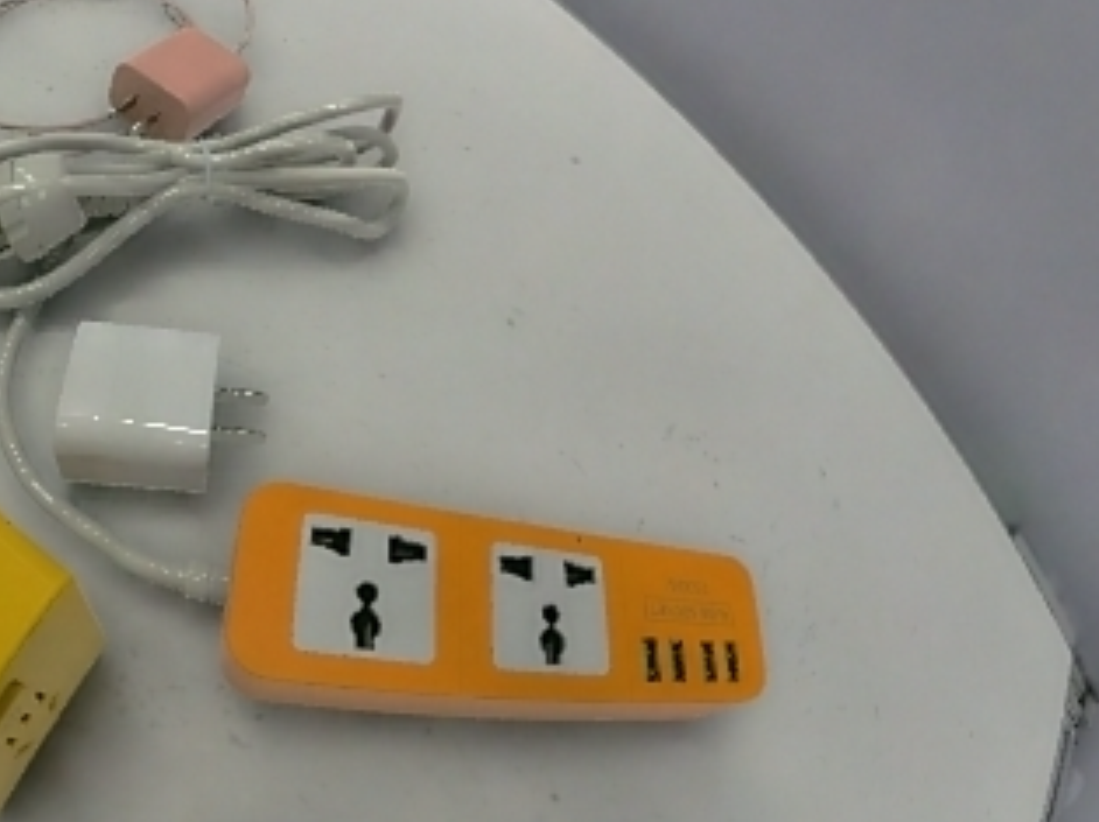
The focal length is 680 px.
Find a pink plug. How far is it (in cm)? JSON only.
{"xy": [169, 68], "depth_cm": 20.6}
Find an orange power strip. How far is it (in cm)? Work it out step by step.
Pixel: (677, 641)
Opposite edges: (466, 716), (486, 518)
Size in pixels = sqrt((486 - 466)^2 + (716 - 518)^2) = 199 px
Physical size ≈ 5.4 cm
Depth = focal length * physical size / size in pixels = 680 * 5.4 / 199 = 18.5 cm
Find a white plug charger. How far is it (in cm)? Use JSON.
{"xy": [141, 411], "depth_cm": 15.4}
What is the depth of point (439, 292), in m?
0.26
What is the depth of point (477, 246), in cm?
27.6
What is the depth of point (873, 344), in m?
0.41
